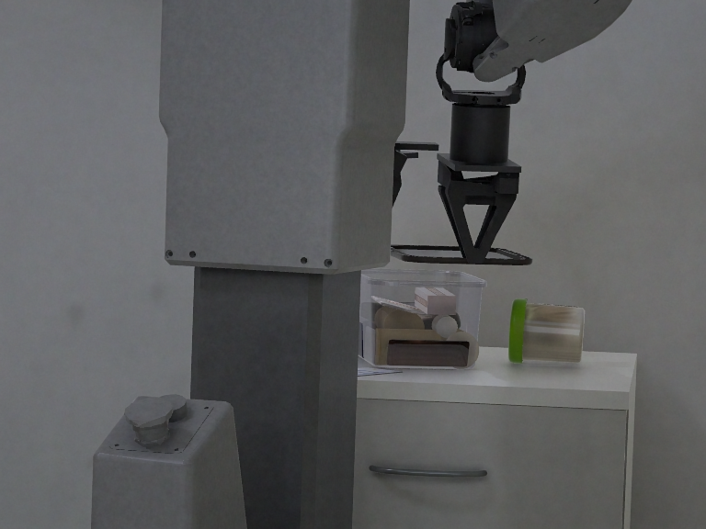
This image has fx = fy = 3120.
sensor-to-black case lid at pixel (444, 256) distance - 10 feet
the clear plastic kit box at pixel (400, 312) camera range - 11 feet
